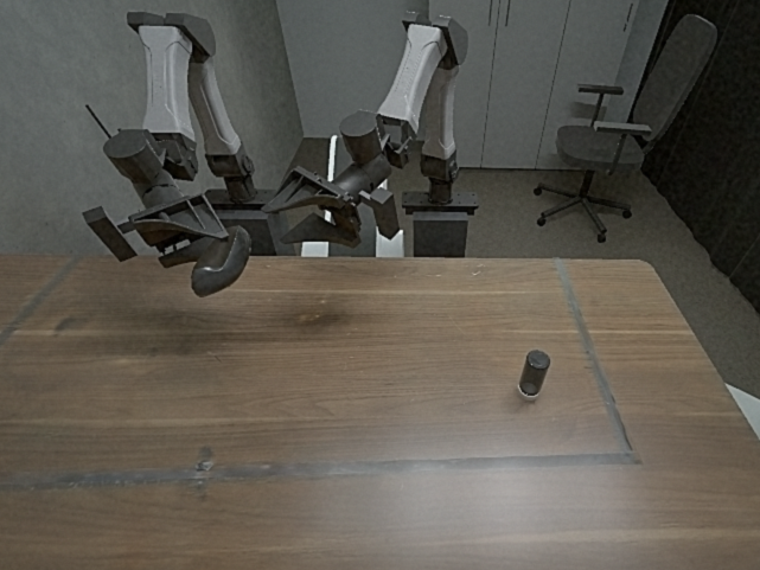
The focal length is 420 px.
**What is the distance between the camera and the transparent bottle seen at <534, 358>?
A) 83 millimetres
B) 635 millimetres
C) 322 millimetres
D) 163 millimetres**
B

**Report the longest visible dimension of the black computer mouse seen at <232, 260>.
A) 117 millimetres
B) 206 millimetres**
A

